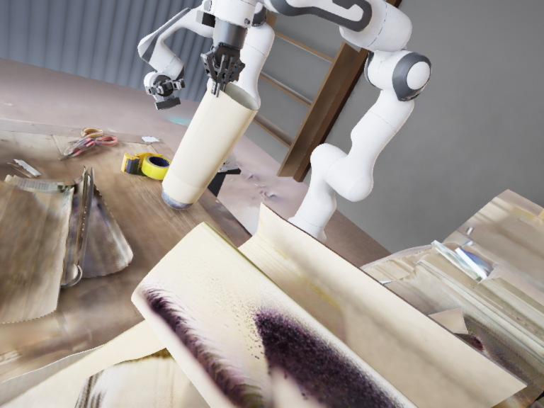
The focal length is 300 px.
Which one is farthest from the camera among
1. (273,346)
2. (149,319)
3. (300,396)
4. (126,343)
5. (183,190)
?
(183,190)

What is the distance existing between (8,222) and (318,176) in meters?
0.82

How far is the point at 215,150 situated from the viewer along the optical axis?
2.826ft

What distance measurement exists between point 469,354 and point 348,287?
0.451ft

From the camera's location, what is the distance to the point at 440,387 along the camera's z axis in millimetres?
327

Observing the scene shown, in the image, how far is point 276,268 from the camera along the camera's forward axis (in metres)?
0.44

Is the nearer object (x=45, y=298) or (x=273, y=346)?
(x=273, y=346)

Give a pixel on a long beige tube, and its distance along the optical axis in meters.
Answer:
(195, 147), 0.861 meters

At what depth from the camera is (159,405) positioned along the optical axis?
32.7 centimetres

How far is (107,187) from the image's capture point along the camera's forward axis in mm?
961

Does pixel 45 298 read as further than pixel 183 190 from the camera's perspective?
No

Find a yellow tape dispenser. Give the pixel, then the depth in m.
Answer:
(146, 168), 1.088 m

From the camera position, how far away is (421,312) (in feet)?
1.05

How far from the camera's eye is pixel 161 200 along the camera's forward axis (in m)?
1.03

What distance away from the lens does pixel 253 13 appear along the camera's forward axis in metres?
0.68

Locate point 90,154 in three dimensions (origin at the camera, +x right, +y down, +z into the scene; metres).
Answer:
(-0.655, -0.177, 1.073)

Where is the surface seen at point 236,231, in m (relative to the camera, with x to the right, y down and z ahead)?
(-0.128, 0.100, 1.062)

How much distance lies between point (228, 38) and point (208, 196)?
0.63m

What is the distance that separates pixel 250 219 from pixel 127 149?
1366 mm
